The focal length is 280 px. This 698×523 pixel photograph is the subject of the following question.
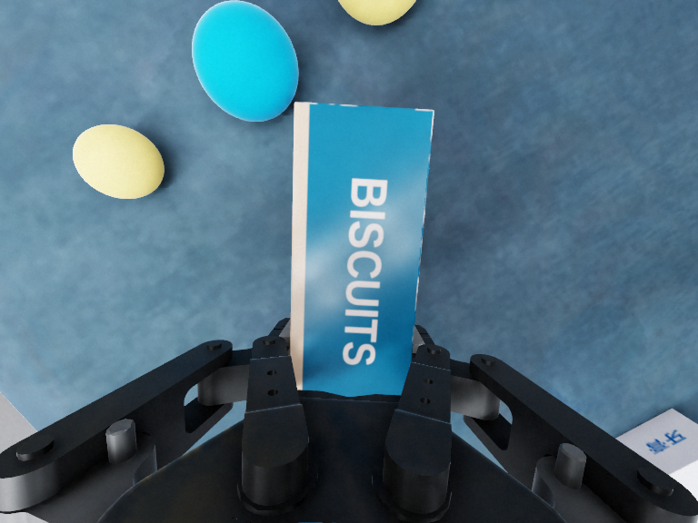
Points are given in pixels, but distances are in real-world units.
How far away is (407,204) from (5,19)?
0.327 metres

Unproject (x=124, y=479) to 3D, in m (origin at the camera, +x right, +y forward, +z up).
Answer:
(-0.046, 0.060, -0.045)

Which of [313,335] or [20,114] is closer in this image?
[313,335]

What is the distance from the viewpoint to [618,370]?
23.3 centimetres

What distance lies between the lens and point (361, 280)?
0.357 feet

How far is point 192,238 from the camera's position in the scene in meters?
0.232

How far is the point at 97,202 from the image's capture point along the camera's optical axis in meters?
0.231

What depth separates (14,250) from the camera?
242 mm

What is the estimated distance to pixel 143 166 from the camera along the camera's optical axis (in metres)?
0.191

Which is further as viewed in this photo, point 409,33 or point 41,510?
point 409,33

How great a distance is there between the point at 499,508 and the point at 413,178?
9.1cm

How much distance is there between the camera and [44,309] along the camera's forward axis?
250 millimetres

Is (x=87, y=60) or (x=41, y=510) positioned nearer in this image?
(x=41, y=510)

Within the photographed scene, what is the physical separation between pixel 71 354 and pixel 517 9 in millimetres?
446

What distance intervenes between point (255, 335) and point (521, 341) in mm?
224

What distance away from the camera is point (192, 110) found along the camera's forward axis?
0.215 m

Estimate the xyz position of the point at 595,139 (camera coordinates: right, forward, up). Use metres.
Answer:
(0.183, 0.203, 0.090)
